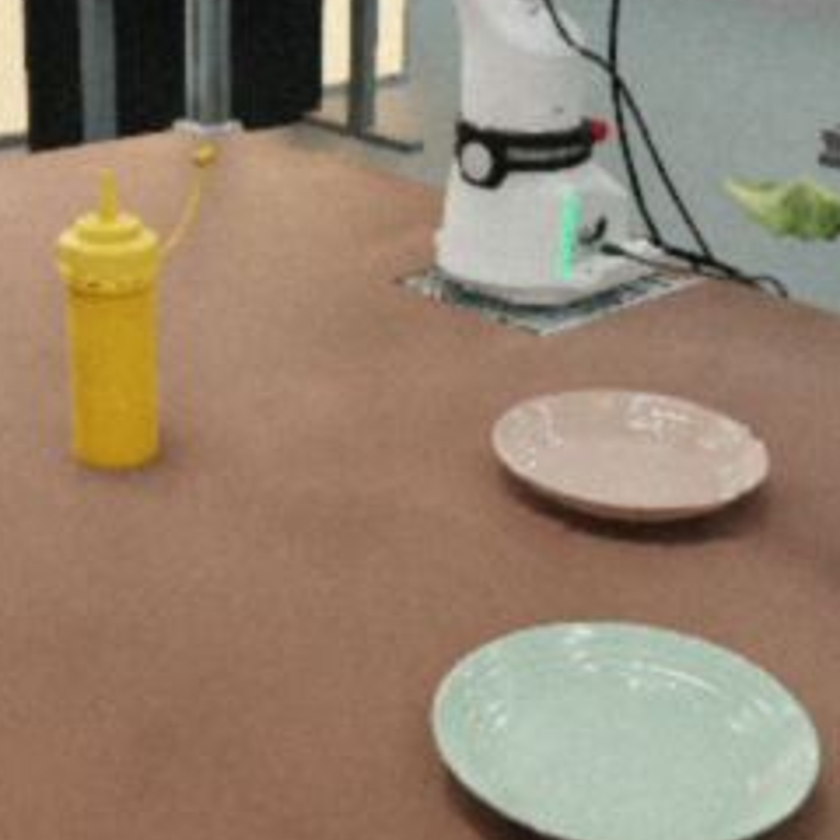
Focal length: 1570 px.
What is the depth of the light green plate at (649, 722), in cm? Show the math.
Physical size: about 19.4 cm
Edges: (437, 740), (814, 740)
Size in pixels = 814 - 437 = 377 px
Depth = focal length * physical size / size in pixels = 1570 * 19.4 / 377 = 80.8 cm
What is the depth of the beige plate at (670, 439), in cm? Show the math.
Physical size: about 19.1 cm
Edges: (500, 456), (765, 456)
Size in pixels = 765 - 500 = 265 px
Depth = focal length * physical size / size in pixels = 1570 * 19.1 / 265 = 113.2 cm
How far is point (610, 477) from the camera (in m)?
1.130
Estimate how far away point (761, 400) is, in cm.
129.2
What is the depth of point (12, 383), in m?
1.232
